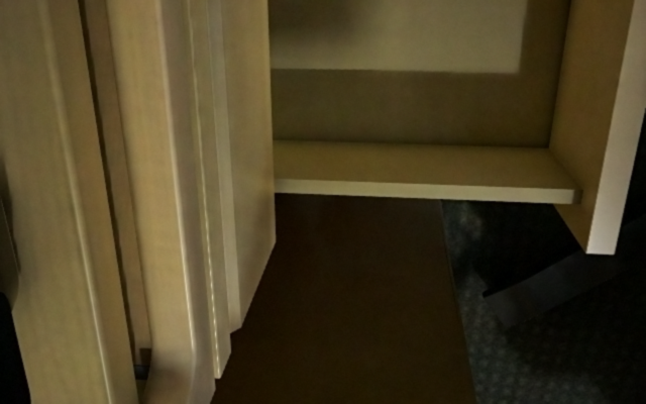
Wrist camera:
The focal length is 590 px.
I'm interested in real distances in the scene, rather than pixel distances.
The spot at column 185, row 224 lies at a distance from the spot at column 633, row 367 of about 103.2cm.
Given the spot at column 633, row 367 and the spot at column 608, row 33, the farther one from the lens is the spot at column 633, row 367.
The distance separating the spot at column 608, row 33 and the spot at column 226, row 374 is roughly 35.5cm.
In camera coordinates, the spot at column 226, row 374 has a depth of 44.3cm.
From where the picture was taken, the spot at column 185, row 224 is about 22.4cm away.
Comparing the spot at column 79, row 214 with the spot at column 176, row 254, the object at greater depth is the spot at column 176, row 254.
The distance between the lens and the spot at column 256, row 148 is 34.4cm.
